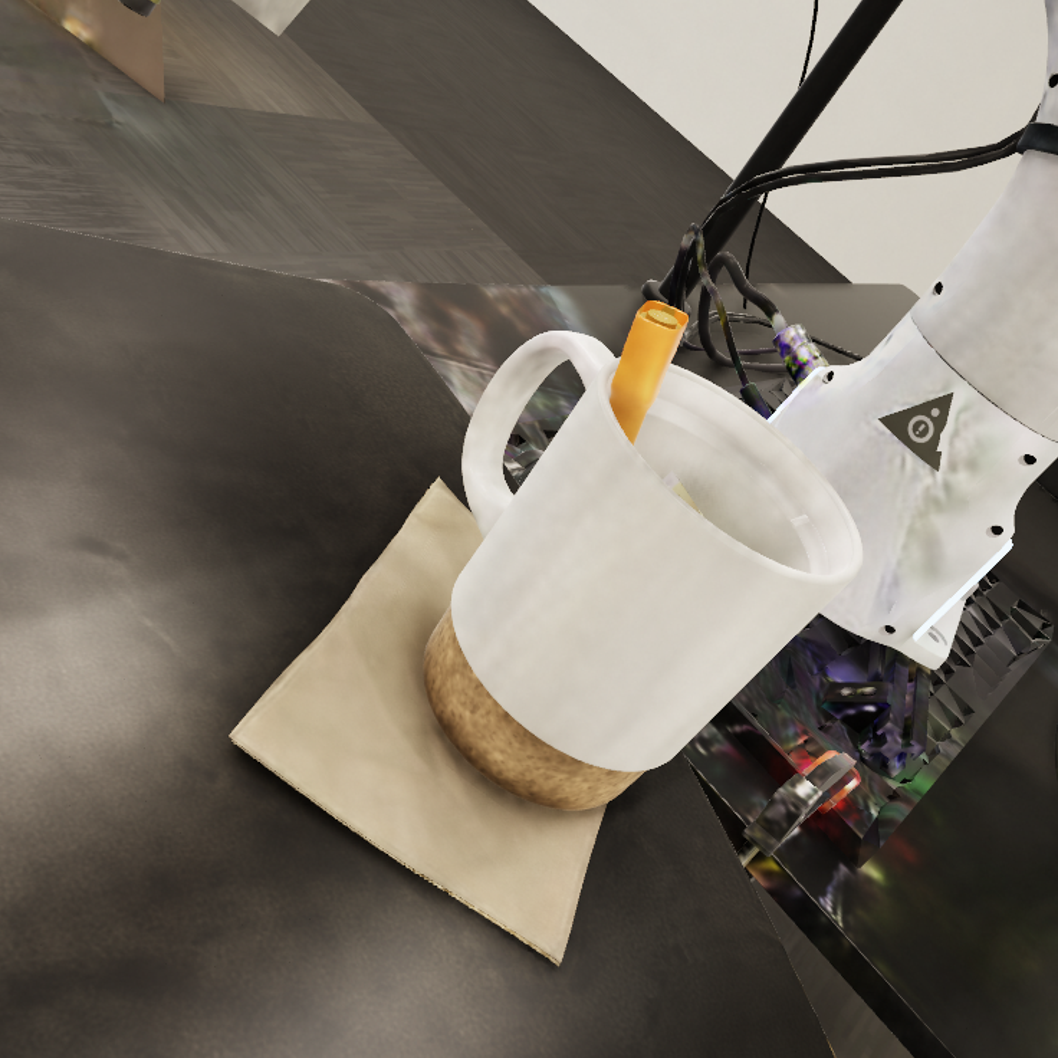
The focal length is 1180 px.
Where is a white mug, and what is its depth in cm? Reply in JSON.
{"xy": [603, 603], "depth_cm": 30.4}
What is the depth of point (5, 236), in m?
0.414
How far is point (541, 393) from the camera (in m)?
0.751
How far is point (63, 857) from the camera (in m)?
0.264
